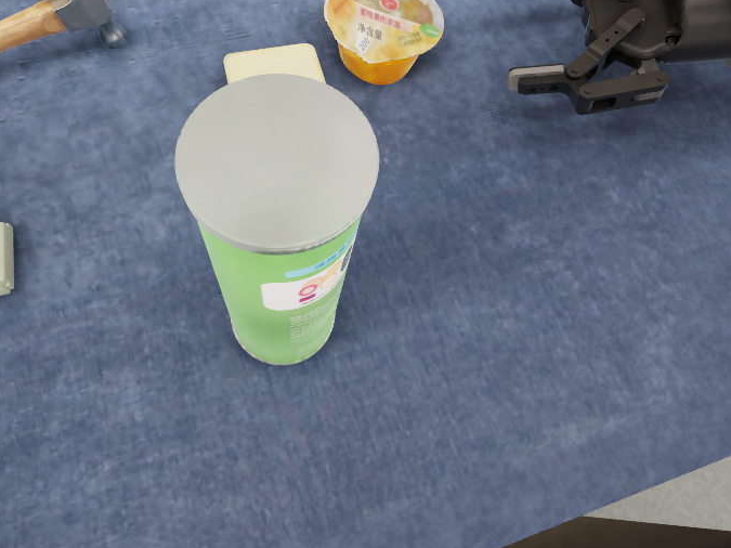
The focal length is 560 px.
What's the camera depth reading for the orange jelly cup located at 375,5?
43.3 cm
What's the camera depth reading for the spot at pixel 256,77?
19.8 cm
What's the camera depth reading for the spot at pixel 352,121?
19.6 cm
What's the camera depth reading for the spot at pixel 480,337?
39.5 cm
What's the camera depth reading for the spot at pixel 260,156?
18.7 cm
